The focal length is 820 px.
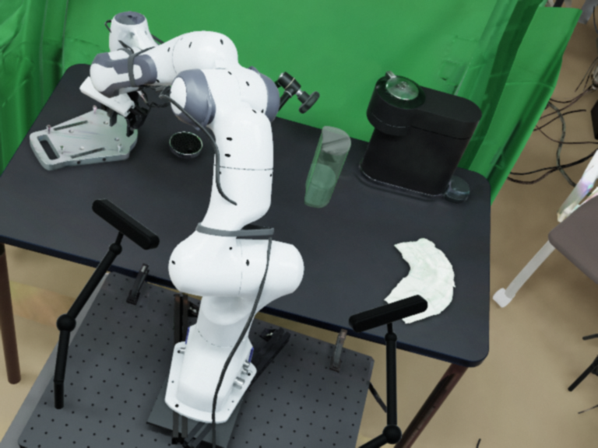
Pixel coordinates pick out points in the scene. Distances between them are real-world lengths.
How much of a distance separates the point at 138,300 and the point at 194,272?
45.8 cm

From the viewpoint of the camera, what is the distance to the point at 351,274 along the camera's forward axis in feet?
6.888

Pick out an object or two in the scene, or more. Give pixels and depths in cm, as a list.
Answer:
- black coffee machine (423, 163): 226.2 cm
- plate (101, 145): 218.6 cm
- black jointed rod (307, 102): 219.6 cm

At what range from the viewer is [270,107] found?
1579 millimetres

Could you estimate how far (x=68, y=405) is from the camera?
1.698m

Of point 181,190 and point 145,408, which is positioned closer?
point 145,408

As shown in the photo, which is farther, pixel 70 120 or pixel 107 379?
pixel 70 120

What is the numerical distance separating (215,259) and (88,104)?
1.011m

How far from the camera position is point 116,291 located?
1.909 metres

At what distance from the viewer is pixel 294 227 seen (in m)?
2.166

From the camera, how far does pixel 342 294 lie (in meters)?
2.052

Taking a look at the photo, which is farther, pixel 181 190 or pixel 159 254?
pixel 181 190

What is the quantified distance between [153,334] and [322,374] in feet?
1.295

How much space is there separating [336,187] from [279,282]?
2.651 ft

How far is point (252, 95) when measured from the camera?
1.549m

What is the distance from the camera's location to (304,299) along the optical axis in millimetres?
2016

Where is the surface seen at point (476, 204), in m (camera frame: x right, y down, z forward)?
(0.515, -0.055, 2.374)

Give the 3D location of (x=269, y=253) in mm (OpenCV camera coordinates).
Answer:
(-56, 56, 1525)
